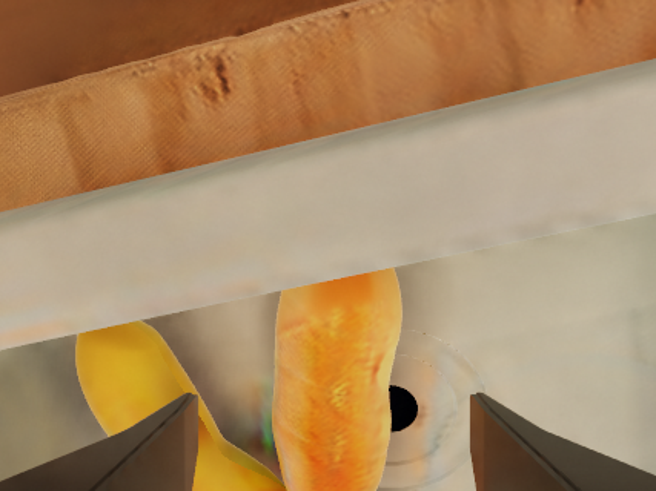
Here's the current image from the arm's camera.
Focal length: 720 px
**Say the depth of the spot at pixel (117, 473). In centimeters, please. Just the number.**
10.0

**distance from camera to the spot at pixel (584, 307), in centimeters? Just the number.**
21.2

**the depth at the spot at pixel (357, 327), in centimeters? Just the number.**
18.7

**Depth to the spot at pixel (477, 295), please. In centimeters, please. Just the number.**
21.0

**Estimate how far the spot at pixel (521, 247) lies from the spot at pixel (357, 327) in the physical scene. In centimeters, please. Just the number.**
5.5

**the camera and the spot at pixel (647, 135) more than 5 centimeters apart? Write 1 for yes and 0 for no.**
1

